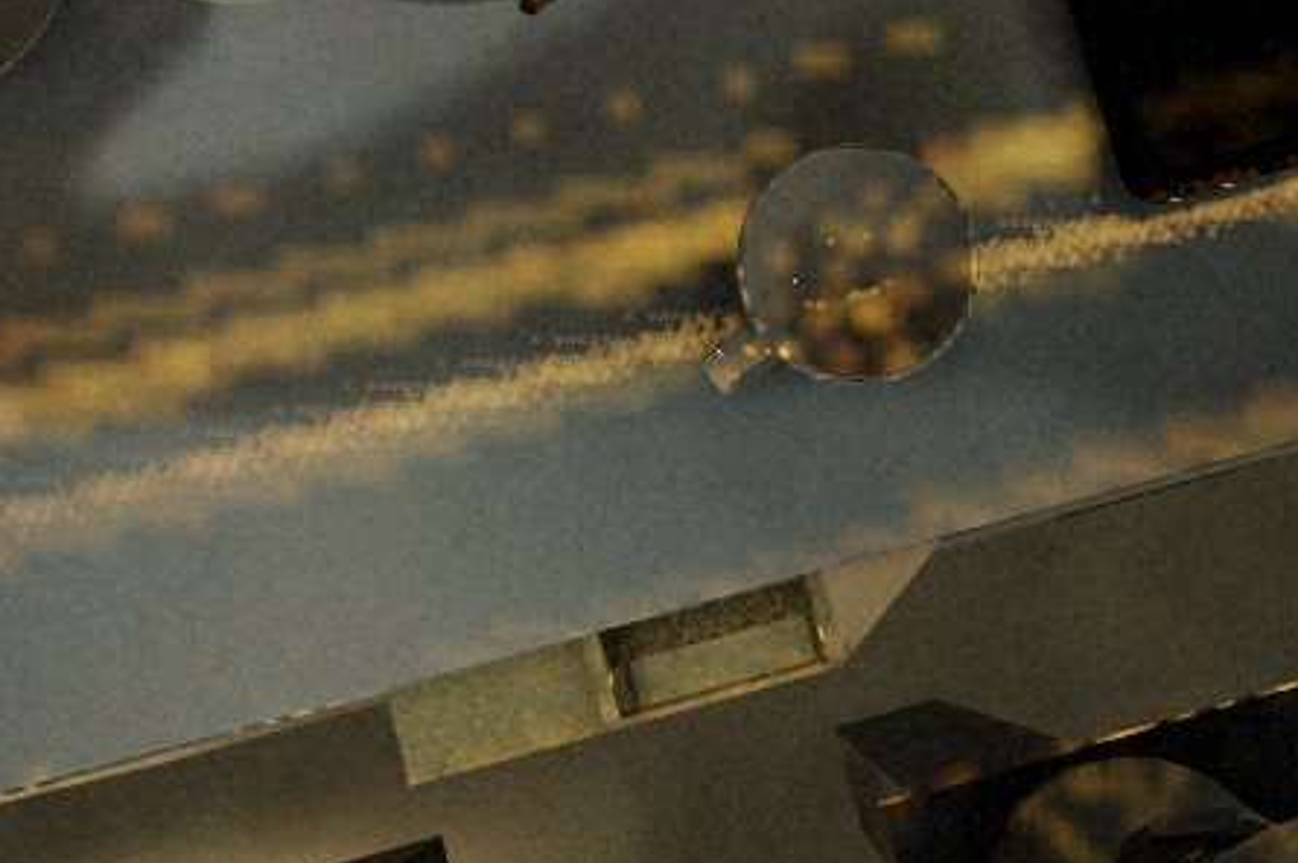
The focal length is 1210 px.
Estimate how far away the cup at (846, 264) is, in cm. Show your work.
True size ≈ 10.7 cm
Opposite edges: (735, 271), (979, 257)
Size in the image = √((979 - 735)² + (271 - 257)²) = 244 px
Depth = focal length × true size / size in the image = 1210 × 10.7 / 244 = 53.1 cm
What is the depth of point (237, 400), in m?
0.572
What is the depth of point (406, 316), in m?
0.578
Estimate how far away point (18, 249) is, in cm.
57.0
